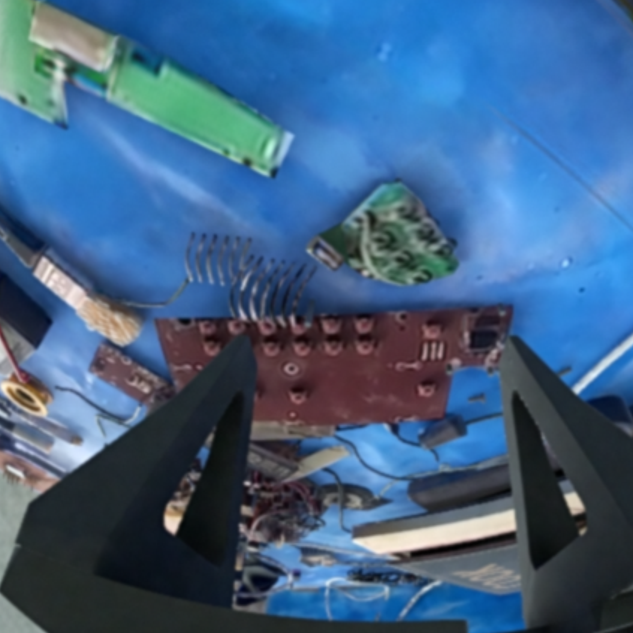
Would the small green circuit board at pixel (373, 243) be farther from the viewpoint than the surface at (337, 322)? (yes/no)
No.

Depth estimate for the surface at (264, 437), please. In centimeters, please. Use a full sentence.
The surface at (264, 437) is at a depth of 23.3 centimeters.

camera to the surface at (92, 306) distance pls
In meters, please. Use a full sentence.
The range from the camera to the surface at (92, 306) is 0.199 meters.

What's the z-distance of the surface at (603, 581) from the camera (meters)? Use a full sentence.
In camera coordinates, the surface at (603, 581) has a depth of 0.054 meters.

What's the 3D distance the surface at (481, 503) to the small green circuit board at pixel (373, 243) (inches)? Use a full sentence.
In the real scene, the surface at (481, 503) and the small green circuit board at pixel (373, 243) are separated by 8.7 inches, point to point.

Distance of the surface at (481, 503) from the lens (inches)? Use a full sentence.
The surface at (481, 503) appears at a camera distance of 10.9 inches.

